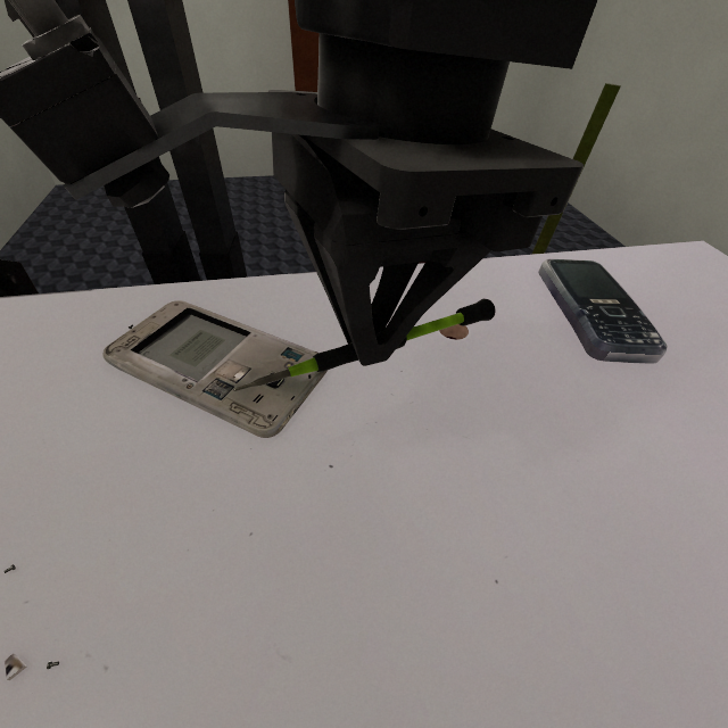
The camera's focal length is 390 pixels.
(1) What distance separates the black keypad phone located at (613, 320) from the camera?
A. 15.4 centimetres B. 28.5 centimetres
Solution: B. 28.5 centimetres
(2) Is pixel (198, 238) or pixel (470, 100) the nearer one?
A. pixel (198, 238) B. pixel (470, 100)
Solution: B. pixel (470, 100)
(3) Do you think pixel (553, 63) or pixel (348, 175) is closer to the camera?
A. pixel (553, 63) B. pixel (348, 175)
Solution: A. pixel (553, 63)
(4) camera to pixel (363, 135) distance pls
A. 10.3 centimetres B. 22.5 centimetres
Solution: A. 10.3 centimetres
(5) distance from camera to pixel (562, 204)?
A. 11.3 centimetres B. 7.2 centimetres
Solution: A. 11.3 centimetres
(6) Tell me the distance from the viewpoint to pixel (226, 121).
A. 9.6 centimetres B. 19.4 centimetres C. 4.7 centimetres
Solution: A. 9.6 centimetres
